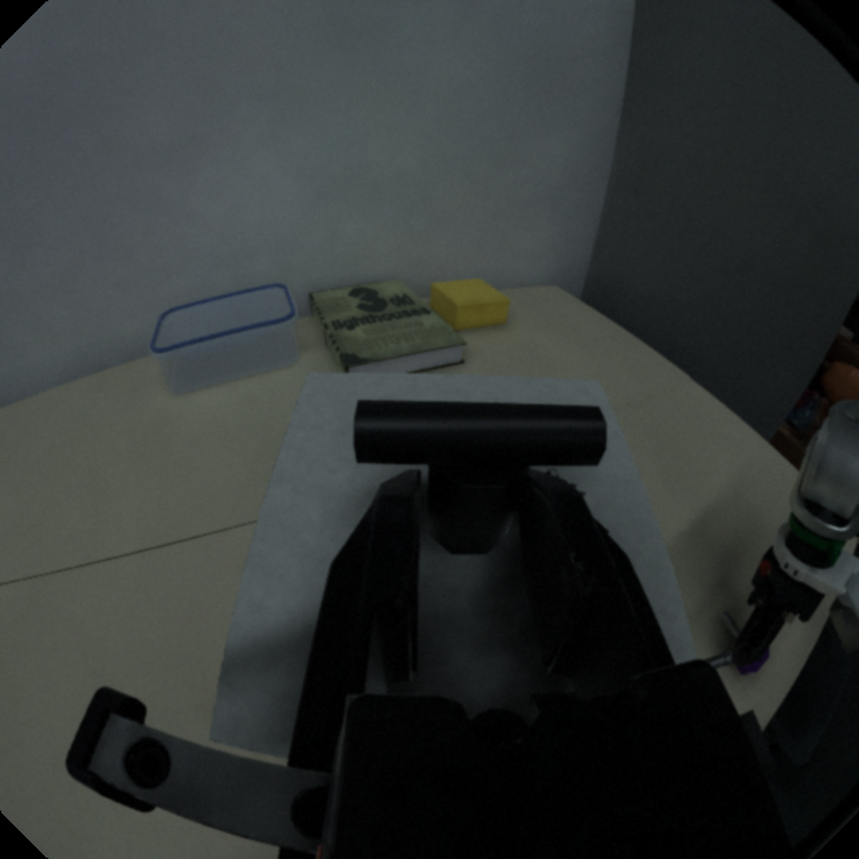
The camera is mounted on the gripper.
Where is the book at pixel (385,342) left-right relative to the gripper fingers, and how far? Answer in millimeters. Say it as you would aloud. Answer: Left: sixty-eight millimetres
Please estimate how far the book lies ahead of the gripper tips along its pointing axis. Answer in millimeters. Say it as you would aloud. Answer: Four hundred seven millimetres
